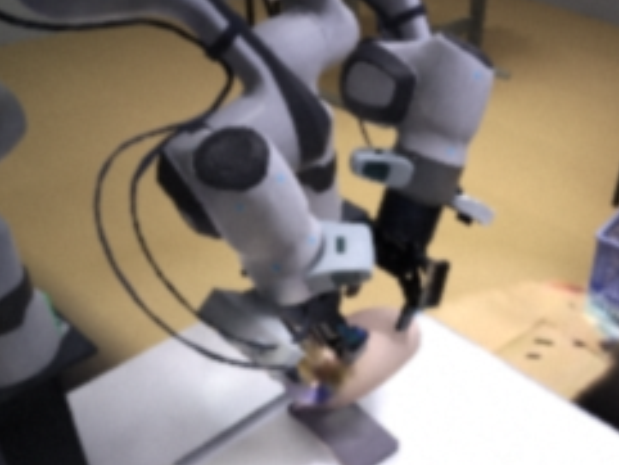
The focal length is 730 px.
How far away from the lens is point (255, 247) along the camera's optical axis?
69.4 cm

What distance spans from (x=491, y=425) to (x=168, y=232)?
1947 millimetres

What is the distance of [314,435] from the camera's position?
3.130 ft

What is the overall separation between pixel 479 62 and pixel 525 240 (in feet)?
6.50

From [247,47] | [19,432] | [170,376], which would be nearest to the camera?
[247,47]

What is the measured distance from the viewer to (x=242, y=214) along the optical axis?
2.174ft

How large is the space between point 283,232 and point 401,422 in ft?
1.37

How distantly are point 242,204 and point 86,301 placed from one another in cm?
189.3

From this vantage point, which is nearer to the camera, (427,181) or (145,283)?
(427,181)

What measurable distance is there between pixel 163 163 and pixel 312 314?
213 millimetres

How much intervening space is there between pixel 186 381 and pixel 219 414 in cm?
11.7

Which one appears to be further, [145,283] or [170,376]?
[145,283]

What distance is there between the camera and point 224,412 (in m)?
1.41

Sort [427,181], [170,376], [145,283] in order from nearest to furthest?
[427,181]
[170,376]
[145,283]

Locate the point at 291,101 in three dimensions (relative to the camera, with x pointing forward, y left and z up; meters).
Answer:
(0.750, 0.015, 0.129)

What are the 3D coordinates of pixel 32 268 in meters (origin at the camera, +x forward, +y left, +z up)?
(2.582, 0.891, -0.124)

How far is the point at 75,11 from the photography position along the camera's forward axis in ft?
2.33

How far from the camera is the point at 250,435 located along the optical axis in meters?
0.98

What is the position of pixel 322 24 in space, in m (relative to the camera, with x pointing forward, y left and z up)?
(1.210, -0.025, 0.331)

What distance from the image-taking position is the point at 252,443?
3.168ft

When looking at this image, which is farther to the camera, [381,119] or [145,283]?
[145,283]

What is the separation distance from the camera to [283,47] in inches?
45.20

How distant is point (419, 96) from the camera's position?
82.3 centimetres
